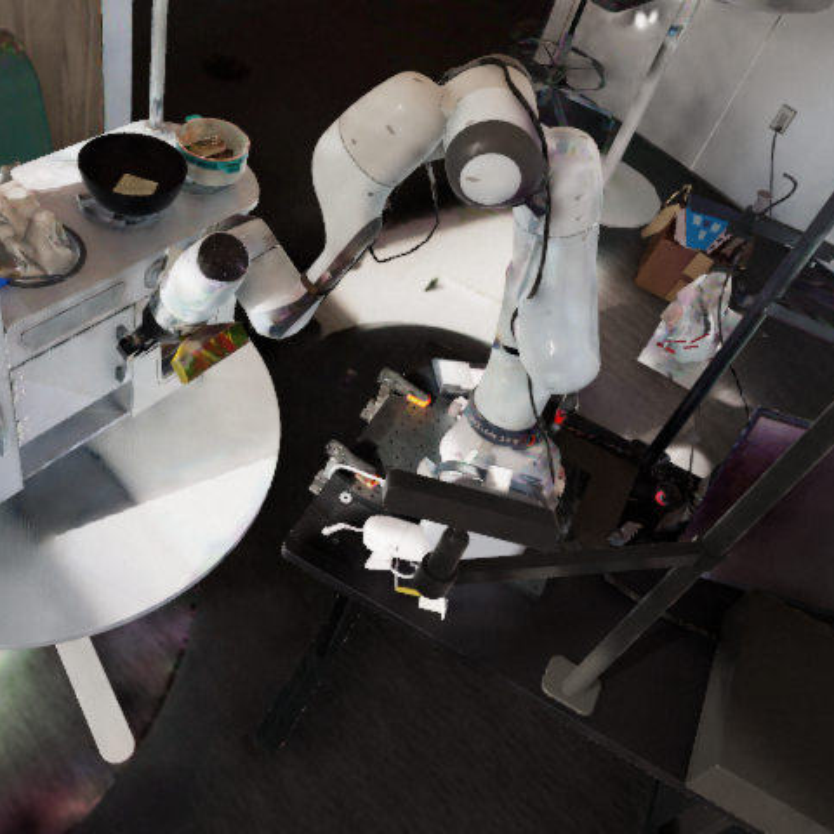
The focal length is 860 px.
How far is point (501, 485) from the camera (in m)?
1.352
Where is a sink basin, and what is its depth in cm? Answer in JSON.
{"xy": [82, 251], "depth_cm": 133.8}
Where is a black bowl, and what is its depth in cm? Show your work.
Location: (101, 174)
Opposite edges: (80, 174), (187, 174)
Size in the image = 187 − 80 = 107 px
Physical size ≈ 17.2 cm
Distance = focal length × physical size ÷ size in the image = 860 × 17.2 ÷ 107 = 138.2 cm
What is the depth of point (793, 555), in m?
1.421
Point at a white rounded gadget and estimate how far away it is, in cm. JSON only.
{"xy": [416, 546], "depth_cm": 137.4}
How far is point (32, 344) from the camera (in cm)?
127.9
